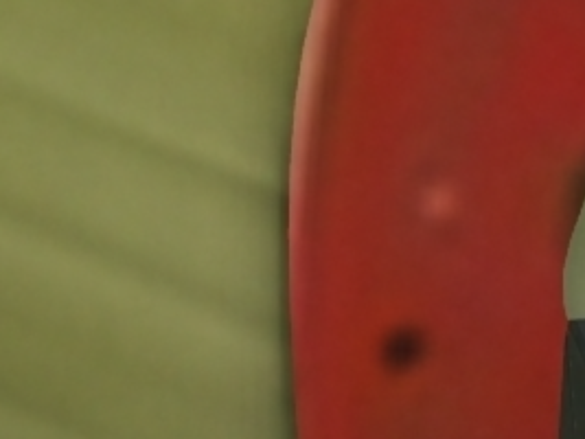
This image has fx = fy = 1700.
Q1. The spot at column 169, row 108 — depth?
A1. 0.193 meters, roughly.

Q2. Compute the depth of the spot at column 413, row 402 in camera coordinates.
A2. It's about 0.174 meters away.

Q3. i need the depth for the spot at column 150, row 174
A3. It's about 0.192 meters away.

